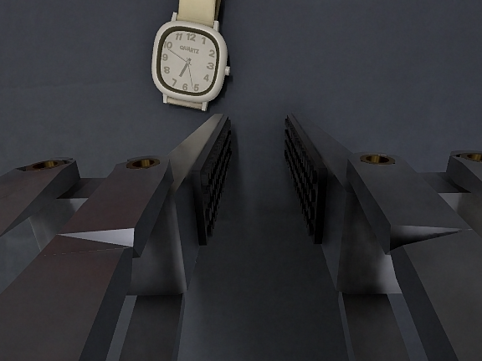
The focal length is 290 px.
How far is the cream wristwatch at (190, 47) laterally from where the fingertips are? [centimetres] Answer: Looks like 3.1 centimetres to the left.
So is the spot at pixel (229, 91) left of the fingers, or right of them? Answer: Looks like left.
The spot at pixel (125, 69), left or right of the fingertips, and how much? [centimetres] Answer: About 6.9 centimetres to the left.
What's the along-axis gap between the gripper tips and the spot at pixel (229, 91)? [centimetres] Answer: The spot at pixel (229, 91) is 2.5 centimetres ahead.
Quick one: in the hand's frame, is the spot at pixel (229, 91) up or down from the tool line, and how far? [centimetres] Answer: It's 1.8 centimetres up.
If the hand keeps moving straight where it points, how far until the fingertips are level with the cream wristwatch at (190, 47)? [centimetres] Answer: About 1.4 centimetres, forward only.
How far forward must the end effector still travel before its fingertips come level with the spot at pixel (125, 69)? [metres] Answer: 0.030 metres in the pointing direction.
